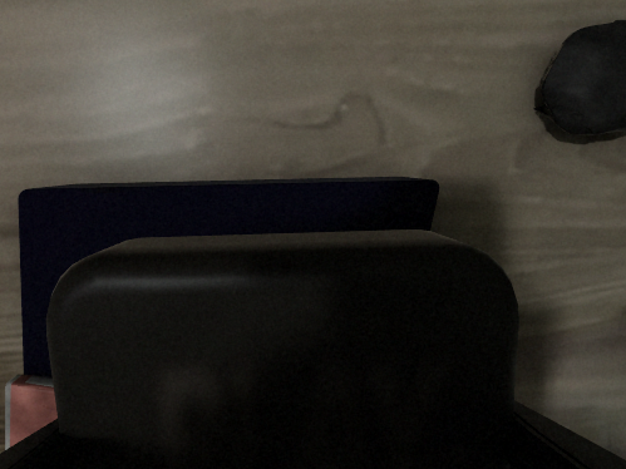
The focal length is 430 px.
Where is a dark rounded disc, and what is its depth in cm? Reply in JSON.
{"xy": [611, 82], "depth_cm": 17.7}
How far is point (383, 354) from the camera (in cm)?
7.6
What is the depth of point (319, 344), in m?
0.075
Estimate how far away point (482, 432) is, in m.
0.078
